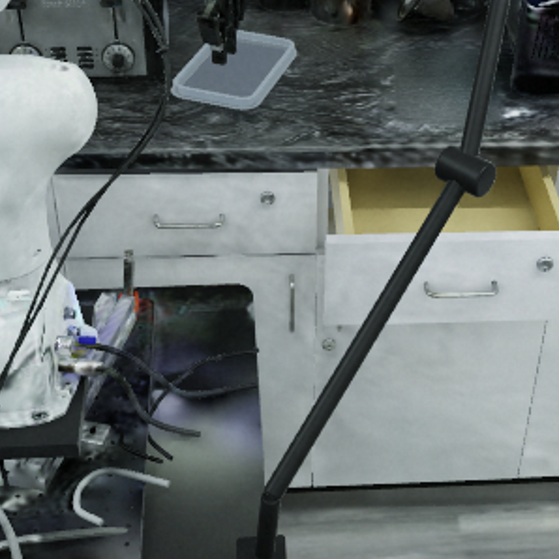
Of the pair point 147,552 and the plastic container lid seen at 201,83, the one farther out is the plastic container lid seen at 201,83.
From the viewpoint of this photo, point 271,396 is 6.9 ft away.
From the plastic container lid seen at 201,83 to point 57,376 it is 2.2 ft.
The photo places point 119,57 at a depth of 6.1 ft.
